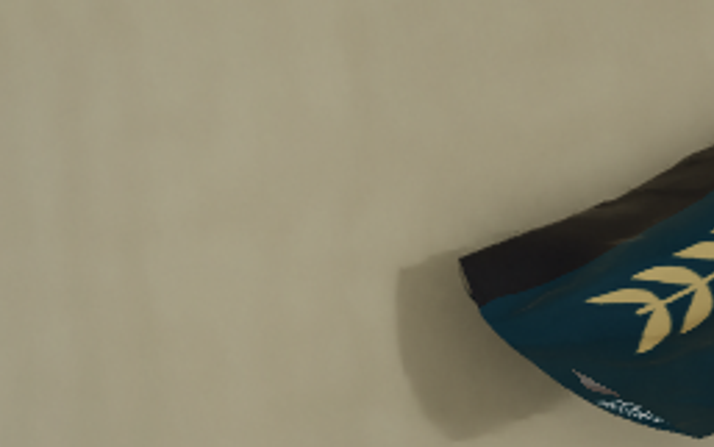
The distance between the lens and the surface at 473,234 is 25.2 centimetres.
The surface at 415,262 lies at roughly 25.1 centimetres from the camera.
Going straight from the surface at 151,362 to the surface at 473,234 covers 4.8 centimetres.
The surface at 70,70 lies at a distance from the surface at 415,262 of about 5.6 centimetres.
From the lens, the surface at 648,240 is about 23.4 centimetres away.
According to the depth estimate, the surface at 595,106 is 25.4 centimetres from the camera.
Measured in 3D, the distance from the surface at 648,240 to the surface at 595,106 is 2.7 centimetres.
